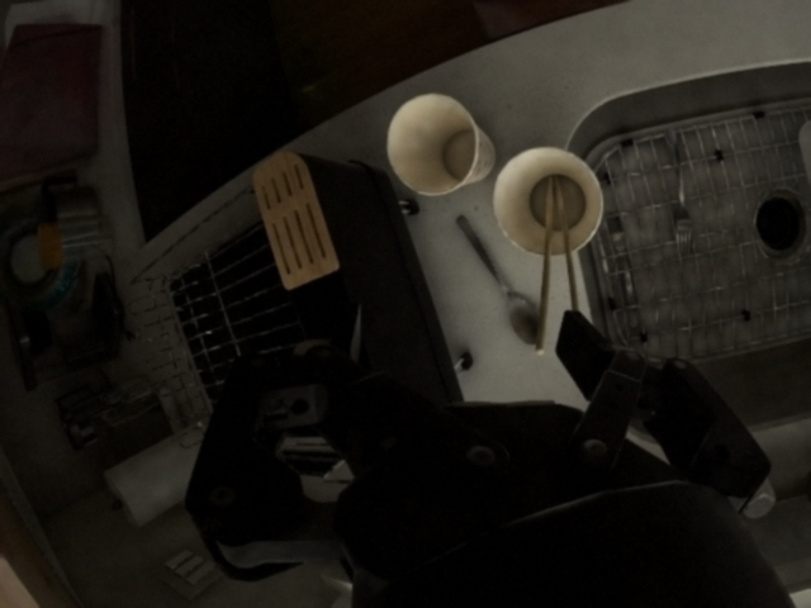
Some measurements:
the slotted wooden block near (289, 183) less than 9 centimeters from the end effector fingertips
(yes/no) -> No
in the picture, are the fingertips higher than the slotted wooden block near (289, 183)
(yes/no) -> No.
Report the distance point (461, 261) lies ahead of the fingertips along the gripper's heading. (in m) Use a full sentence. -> Along where the gripper points, the separation between its tips and point (461, 261) is 0.271 meters.
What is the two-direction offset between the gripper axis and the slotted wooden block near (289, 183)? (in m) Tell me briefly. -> Move the gripper 0.110 meters left and 0.042 meters up.
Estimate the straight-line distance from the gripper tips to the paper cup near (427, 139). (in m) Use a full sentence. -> The separation between the fingertips and the paper cup near (427, 139) measures 0.274 meters.
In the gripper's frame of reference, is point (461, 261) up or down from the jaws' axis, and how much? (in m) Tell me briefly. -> Move the gripper 0.063 meters down.
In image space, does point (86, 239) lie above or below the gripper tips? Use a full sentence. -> Point (86, 239) appears above the gripper tips in the picture.
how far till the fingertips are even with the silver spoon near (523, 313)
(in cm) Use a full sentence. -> In the gripper's forward direction, the gap from the tips to the silver spoon near (523, 313) measures 22.6 centimeters.
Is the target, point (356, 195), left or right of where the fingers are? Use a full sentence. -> Compared with the jaws, point (356, 195) is off to the left.
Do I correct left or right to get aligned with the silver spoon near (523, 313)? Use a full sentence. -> With the gripper as reference, the silver spoon near (523, 313) sits to the right.
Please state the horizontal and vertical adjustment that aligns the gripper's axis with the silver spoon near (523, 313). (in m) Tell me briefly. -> Move the gripper 0.117 meters right and 0.108 meters down.
